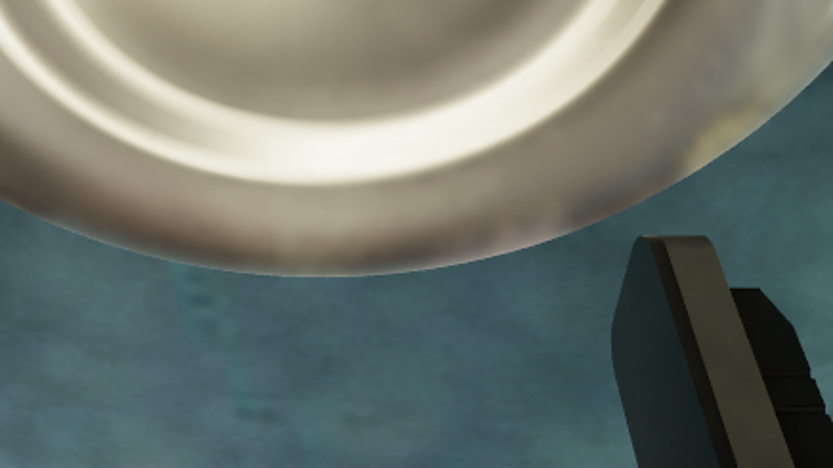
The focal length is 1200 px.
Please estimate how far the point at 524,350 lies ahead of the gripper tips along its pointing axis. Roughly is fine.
2 centimetres.

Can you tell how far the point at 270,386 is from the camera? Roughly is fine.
19 centimetres.

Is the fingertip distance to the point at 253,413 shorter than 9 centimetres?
Yep.

